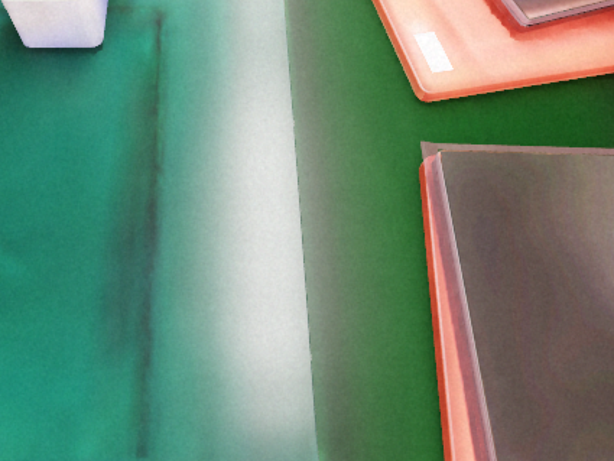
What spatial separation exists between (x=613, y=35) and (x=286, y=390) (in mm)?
406

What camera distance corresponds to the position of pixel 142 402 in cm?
26.5

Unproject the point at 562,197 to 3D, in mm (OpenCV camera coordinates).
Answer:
(160, -21, 332)

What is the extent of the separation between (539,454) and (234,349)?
16.9 centimetres

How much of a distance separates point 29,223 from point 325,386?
0.221 m

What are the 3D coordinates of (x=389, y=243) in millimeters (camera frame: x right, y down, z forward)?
(52, 10, 337)

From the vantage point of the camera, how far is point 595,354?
0.289 metres

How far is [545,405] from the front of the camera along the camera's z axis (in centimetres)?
27.2

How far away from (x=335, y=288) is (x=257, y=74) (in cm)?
18.6

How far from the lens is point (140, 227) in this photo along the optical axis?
1.018 ft

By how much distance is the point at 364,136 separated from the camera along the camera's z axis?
1.224 feet

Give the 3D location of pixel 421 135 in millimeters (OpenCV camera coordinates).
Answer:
(82, -73, 381)

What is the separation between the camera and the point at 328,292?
0.315m

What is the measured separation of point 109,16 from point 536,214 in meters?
0.364

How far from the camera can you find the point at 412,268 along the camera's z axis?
13.05 inches

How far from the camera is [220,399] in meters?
0.273

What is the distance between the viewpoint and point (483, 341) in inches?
11.08
